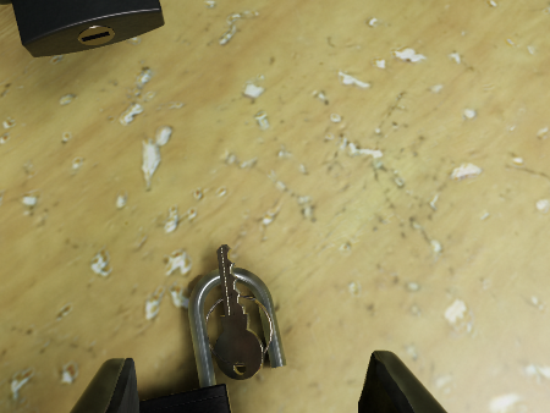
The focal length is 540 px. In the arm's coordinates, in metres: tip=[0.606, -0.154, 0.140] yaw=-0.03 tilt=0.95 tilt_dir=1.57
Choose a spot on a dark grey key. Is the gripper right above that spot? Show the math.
Dark grey key: pixel (235, 350)
Going straight down, the gripper lands at: (249, 387)
Offset right in the picture ≈ -0.004 m
Offset up in the picture ≈ 0.011 m
Picture right, in the arm's axes = (cos(yaw), sin(yaw)) = (cos(-0.03), sin(-0.03)) = (1.000, -0.030)
Picture up, in the arm's axes = (-sin(yaw), cos(yaw)) = (0.030, 1.000)
Move = offset right * picture right + offset up * picture up = -0.004 * (1.000, -0.030) + 0.011 * (0.030, 1.000) = (-0.004, 0.011) m
New position = tip + move = (0.606, -0.154) + (-0.004, 0.011) = (0.602, -0.143) m
Distance to move = sqrt((-0.004)^2 + 0.011^2) = 0.012 m
Lined up (within 0.02 m)? 0.012 < 0.02, so yes
